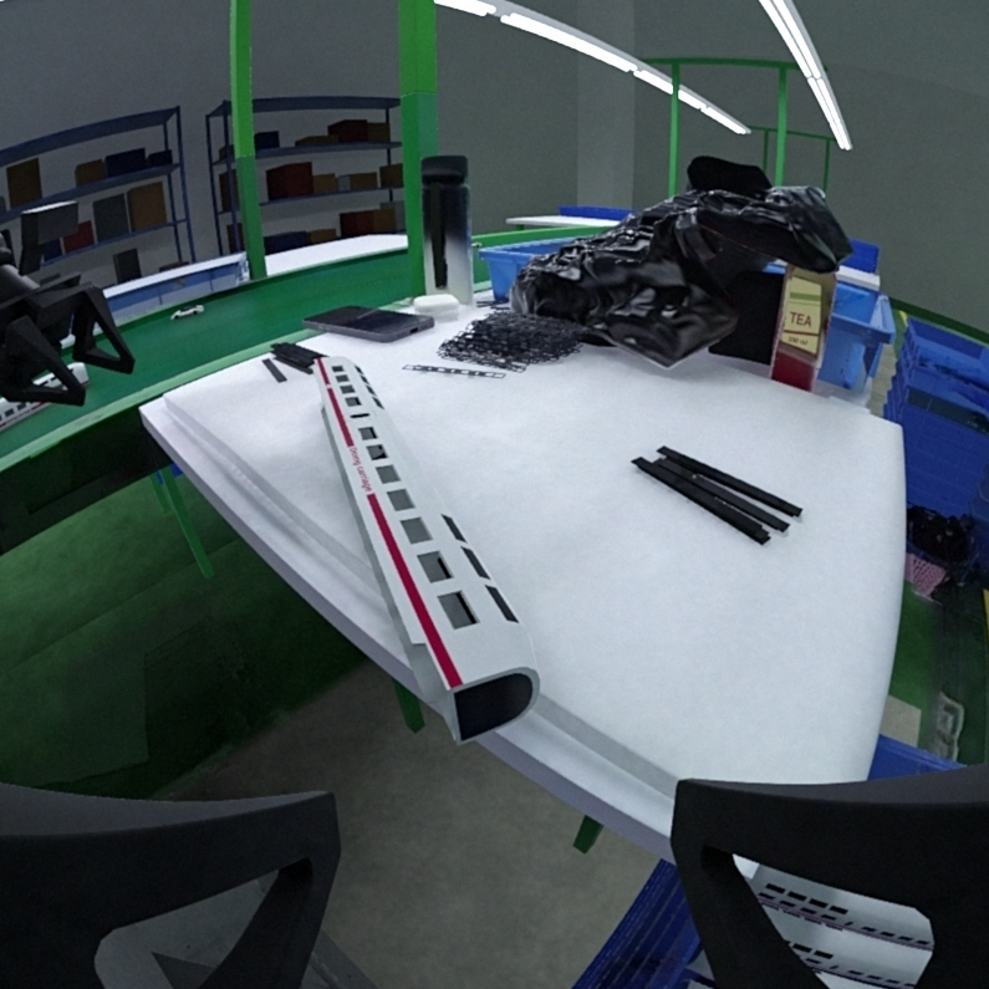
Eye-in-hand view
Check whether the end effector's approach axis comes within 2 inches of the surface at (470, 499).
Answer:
no
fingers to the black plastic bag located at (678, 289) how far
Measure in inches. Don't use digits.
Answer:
seventeen inches
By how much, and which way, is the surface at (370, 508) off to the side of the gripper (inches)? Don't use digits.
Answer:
two inches left
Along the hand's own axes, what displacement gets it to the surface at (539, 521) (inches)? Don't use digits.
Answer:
one inch right, then two inches up, then seven inches forward
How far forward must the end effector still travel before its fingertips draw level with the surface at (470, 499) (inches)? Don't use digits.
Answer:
seven inches
